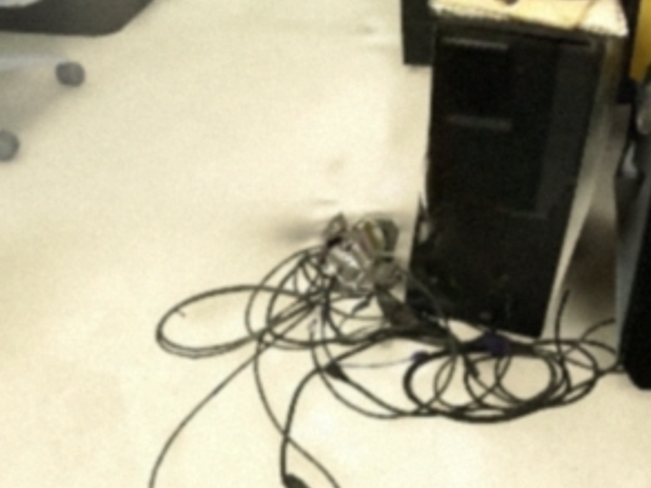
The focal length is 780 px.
lens-to-surface at (400,411) distance (mm)	1164
lens-to-surface at (346,364) distance (mm)	1245
lens-to-black computer @ (571,34) distance (mm)	960
lens-to-surface at (288,437) distance (mm)	1136
